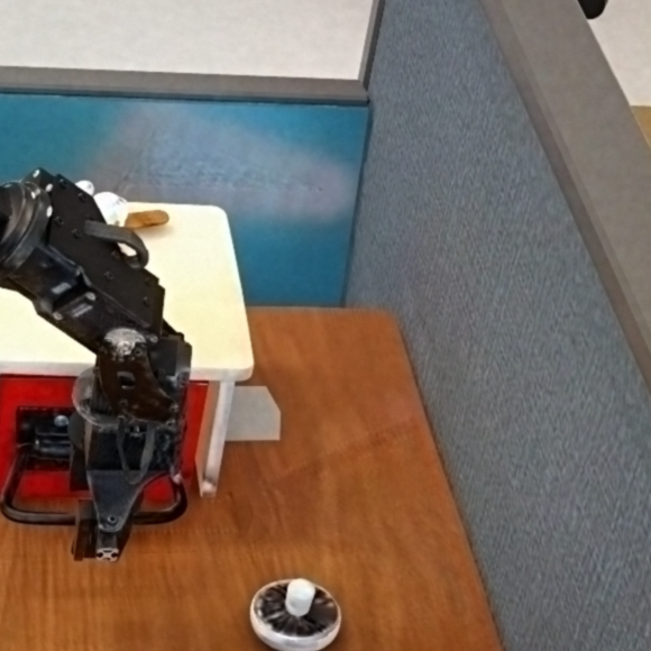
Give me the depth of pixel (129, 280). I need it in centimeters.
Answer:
About 100.0 centimeters.
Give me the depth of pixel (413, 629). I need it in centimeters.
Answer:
About 117.9 centimeters.
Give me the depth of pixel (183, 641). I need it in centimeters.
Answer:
About 114.5 centimeters.
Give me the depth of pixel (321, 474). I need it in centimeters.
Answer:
About 126.7 centimeters.
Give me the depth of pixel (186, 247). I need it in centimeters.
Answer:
About 124.8 centimeters.
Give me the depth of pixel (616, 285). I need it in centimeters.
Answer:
About 101.9 centimeters.
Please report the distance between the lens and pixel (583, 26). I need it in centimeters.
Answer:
Around 119.8 centimeters.
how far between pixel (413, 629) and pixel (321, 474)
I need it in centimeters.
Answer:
roughly 12.8 centimeters
